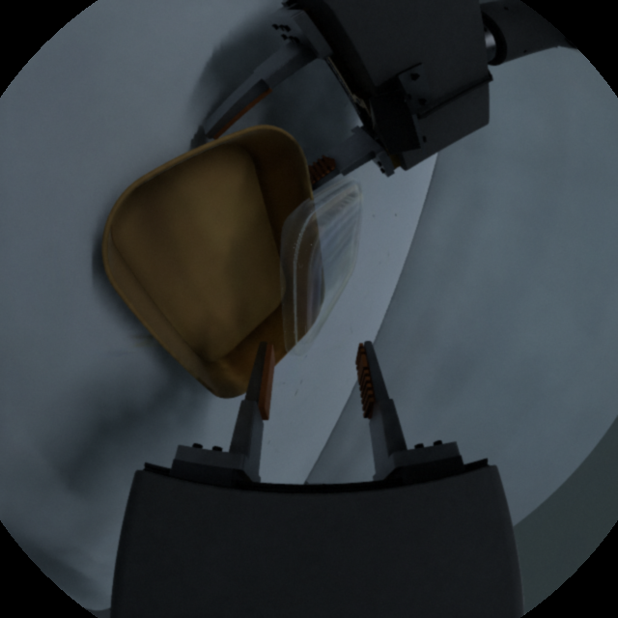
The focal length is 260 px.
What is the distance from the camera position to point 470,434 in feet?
1.411

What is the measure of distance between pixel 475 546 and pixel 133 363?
7.75 inches

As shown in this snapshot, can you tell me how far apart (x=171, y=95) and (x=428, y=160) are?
0.444 metres

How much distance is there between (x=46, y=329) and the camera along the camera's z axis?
0.086 meters

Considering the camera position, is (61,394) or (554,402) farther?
(554,402)

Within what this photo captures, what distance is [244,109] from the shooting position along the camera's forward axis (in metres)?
0.096

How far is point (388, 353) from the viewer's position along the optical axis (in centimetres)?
53.6

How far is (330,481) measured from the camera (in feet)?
2.223

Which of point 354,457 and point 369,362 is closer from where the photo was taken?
point 369,362

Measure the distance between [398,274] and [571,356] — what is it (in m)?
0.398

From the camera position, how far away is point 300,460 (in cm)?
55.6

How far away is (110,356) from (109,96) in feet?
0.478

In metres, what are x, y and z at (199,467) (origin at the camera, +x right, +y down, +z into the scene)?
(-0.038, 0.055, 0.071)

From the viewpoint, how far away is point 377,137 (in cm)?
10.2

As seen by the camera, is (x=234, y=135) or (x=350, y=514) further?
(x=234, y=135)

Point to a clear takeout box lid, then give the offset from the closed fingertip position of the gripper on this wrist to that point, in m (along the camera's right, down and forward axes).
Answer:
(323, 261), offset (0.006, -0.056, 0.031)

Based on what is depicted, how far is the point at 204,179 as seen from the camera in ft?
0.412

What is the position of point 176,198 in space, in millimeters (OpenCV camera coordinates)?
(-72, -60, 118)
